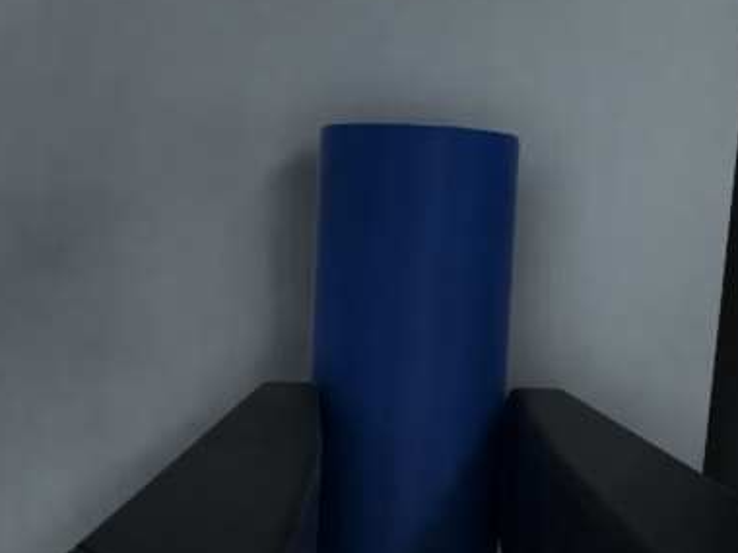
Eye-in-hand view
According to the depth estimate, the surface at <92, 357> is 4.6 inches from the camera.
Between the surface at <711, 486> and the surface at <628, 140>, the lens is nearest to the surface at <711, 486>.
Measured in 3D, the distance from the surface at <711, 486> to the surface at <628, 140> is 1.5 inches.
